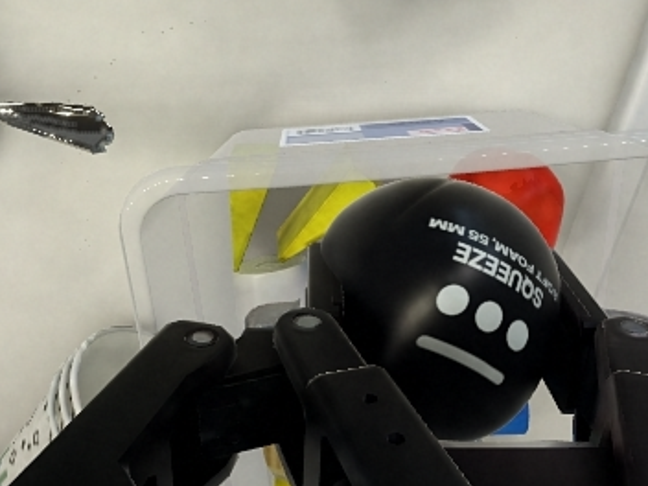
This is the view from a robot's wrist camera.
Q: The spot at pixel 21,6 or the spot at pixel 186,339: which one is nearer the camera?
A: the spot at pixel 186,339
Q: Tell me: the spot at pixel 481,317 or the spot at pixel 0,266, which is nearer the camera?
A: the spot at pixel 481,317
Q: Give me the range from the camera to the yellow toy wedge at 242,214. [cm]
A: 33.2 centimetres
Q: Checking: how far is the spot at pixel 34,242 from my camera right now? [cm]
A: 36.8 centimetres
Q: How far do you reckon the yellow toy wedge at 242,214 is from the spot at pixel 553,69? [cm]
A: 16.4 centimetres
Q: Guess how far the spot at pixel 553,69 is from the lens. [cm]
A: 33.6 centimetres
